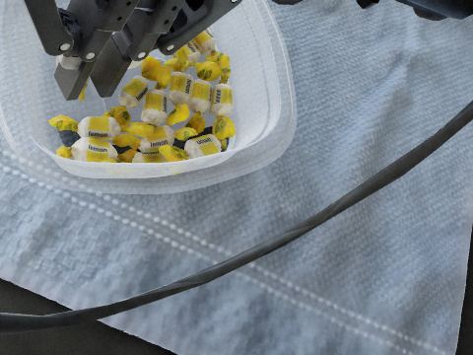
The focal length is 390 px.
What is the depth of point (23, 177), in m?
0.24
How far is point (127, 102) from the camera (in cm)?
25.7
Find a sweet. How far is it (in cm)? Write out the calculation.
Location: (159, 133)
Edge pixels: (120, 146), (195, 130)
Size in pixels = sqrt((195 - 120)**2 + (146 - 130)**2) = 77 px
Physical size ~ 5.0 cm
Distance from the camera = focal length * physical size / size in pixels = 390 * 5.0 / 77 = 25.3 cm
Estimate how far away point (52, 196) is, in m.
0.23
